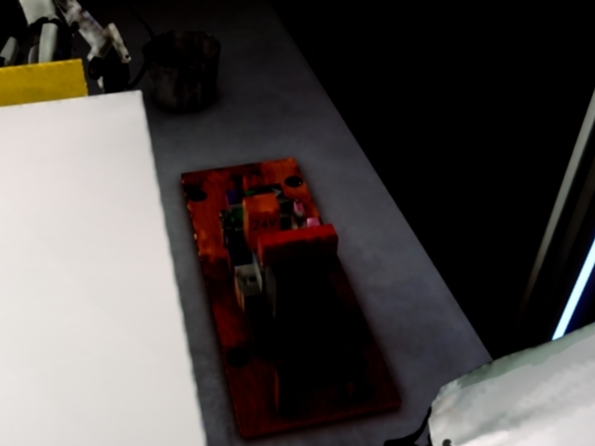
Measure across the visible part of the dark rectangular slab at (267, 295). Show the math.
Actual size ≈ 12.3 cm
Opposite edges: (211, 308), (346, 277)
Size in pixels = sqrt((346 - 211)^2 + (308 - 277)^2) = 139 px
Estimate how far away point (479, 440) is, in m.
0.211
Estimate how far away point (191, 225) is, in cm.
66.4
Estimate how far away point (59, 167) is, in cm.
32.7
